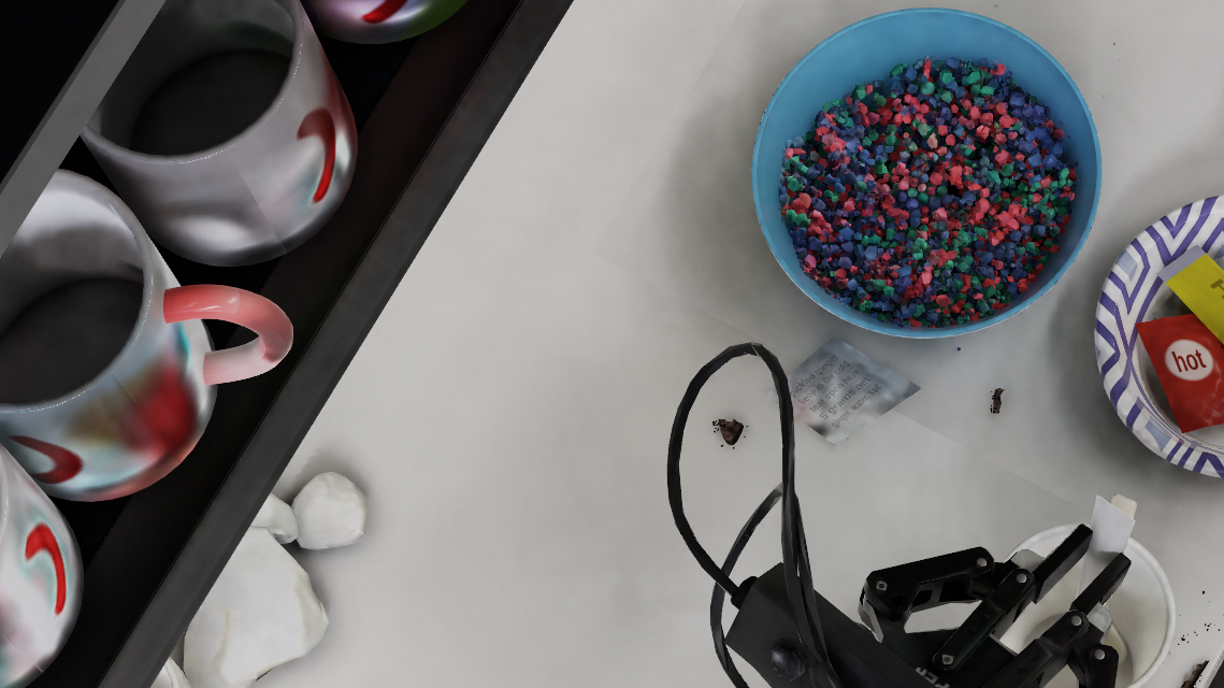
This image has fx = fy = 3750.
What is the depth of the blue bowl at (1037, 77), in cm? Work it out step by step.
Real size ~ 17.6 cm
Opposite edges: (751, 173), (1102, 173)
Size in the image = 1102 - 751 = 351 px
Depth = focal length * real size / size in the image = 3750 * 17.6 / 351 = 188.0 cm
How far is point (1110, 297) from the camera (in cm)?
187.5
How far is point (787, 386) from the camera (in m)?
1.531
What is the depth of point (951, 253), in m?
1.883
